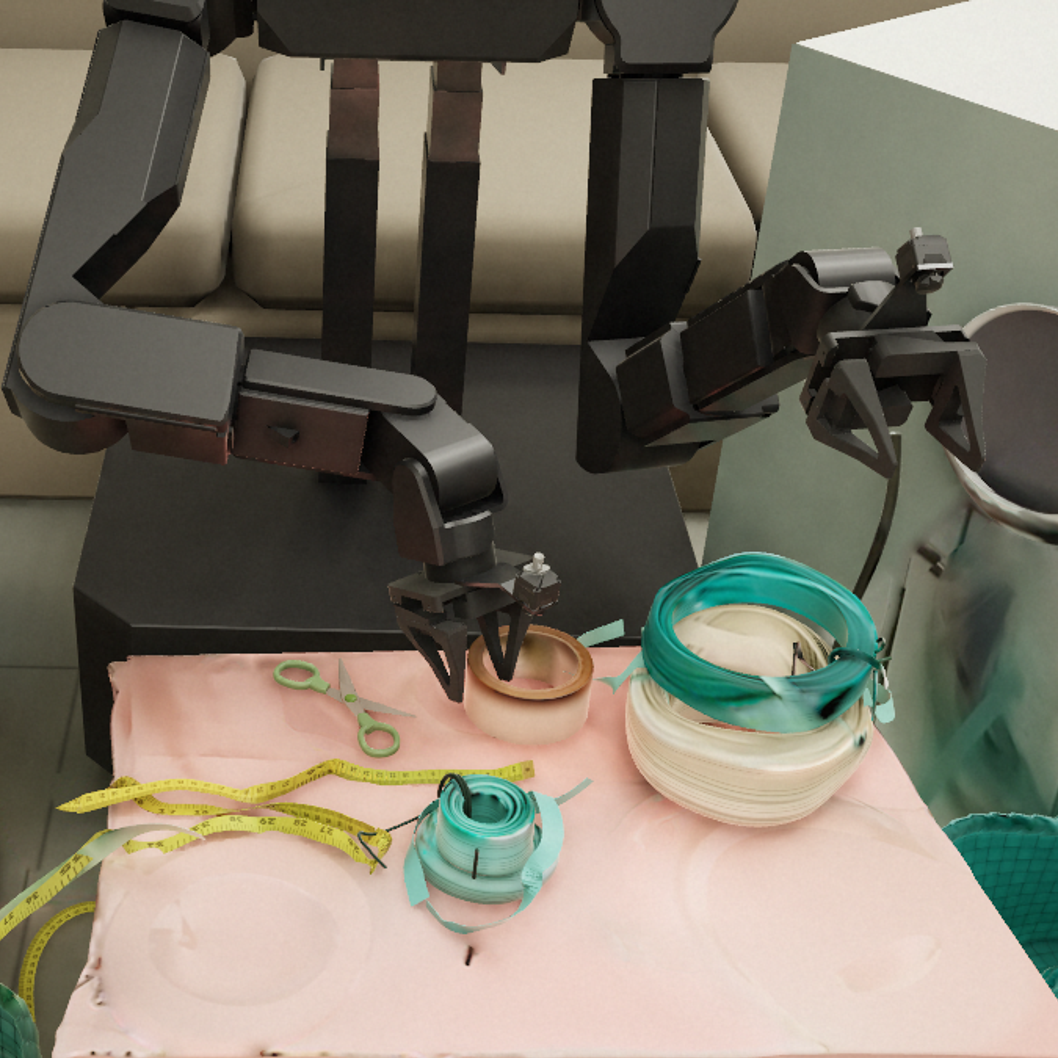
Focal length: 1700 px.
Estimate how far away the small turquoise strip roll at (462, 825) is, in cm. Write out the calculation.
Physical size ≈ 8.9 cm
Opposite edges: (461, 776), (465, 901)
Apparent size = √((465 − 461)² + (901 − 776)²) = 125 px
Depth = focal length × physical size / apparent size = 1700 × 8.9 / 125 = 121.0 cm
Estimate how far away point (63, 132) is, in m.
2.149
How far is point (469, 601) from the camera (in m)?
1.294
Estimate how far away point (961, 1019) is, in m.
1.128
